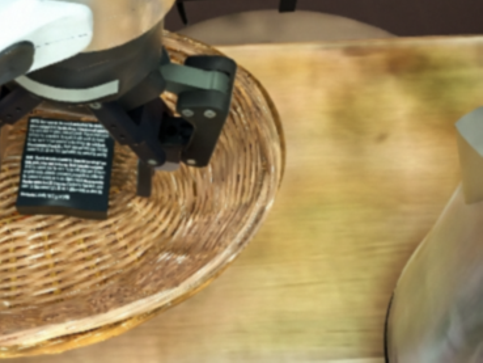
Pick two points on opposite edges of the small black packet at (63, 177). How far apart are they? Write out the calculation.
Physical size ~ 4.7 cm
Edge pixels: (60, 214), (70, 120)
Apparent size = sqrt((70 - 60)**2 + (214 - 120)**2) = 95 px
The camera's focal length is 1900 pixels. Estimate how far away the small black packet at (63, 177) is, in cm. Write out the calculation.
Depth = focal length * physical size / apparent size = 1900 * 4.7 / 95 = 94.0 cm
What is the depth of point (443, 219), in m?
0.84
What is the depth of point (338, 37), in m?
1.38
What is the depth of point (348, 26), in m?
1.38
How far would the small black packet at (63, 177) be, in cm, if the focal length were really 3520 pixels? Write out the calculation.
Depth = focal length * physical size / apparent size = 3520 * 4.7 / 95 = 174.1 cm
